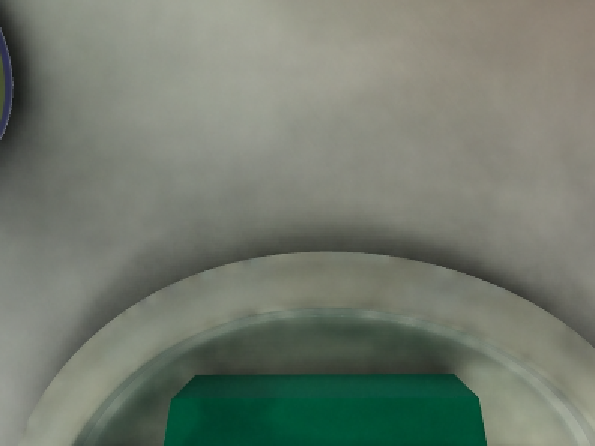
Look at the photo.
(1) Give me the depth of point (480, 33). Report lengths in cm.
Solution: 8.6
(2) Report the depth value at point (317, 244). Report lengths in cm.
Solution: 9.9
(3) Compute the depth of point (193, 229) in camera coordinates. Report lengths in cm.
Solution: 10.0
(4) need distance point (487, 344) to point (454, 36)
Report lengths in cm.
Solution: 6.0
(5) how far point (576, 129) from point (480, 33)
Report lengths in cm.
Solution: 2.8
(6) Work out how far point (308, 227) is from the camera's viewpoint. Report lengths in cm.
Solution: 9.9
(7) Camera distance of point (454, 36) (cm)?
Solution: 8.6
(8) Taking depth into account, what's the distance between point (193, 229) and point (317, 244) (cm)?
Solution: 2.7
